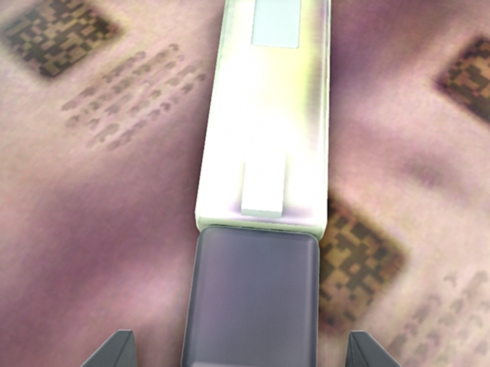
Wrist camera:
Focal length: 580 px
- Would moving the gripper 8cm in its pointing direction leave it still before the spot at pixel [85, 196]?
- Nope.
- In the left-right direction, how far is the spot at pixel [37, 232] from the fingers?
- Close to 4.4cm left.
- Specify the displacement of the fingertips to the spot at pixel [376, 102], resolved along the gripper's left-right, up-down and forward-back axes.
- 3.4cm right, 2.8cm up and 5.7cm forward, gripper frame.
- sideways + vertical offset from gripper axis to the spot at pixel [85, 196]
- Roughly 3.5cm left and 1.5cm up.
- How far to go forward till I'm level with the spot at pixel [37, 232]?
- About 2.6cm, forward only.
